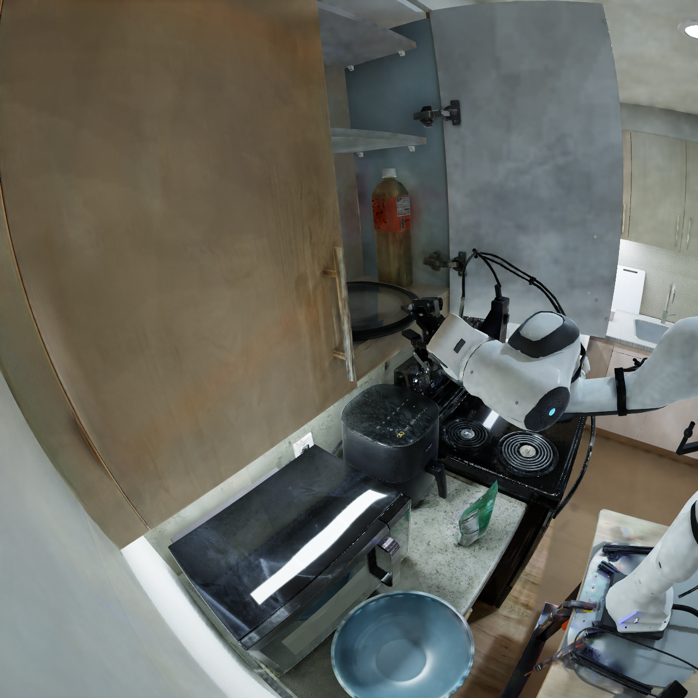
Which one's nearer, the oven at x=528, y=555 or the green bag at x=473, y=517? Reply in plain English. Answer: The nearer to the camera, of the oven at x=528, y=555 and the green bag at x=473, y=517, is the green bag.
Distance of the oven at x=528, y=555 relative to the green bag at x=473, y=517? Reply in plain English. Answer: In the real scene, the green bag at x=473, y=517 and the oven at x=528, y=555 are separated by 19.7 inches, point to point.
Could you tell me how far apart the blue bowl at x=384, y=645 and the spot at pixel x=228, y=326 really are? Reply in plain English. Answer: The straight-line distance between the blue bowl at x=384, y=645 and the spot at pixel x=228, y=326 is 31.5 inches.
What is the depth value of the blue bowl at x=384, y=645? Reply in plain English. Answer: Relative to the camera, the blue bowl at x=384, y=645 sits at a depth of 24.3 inches.
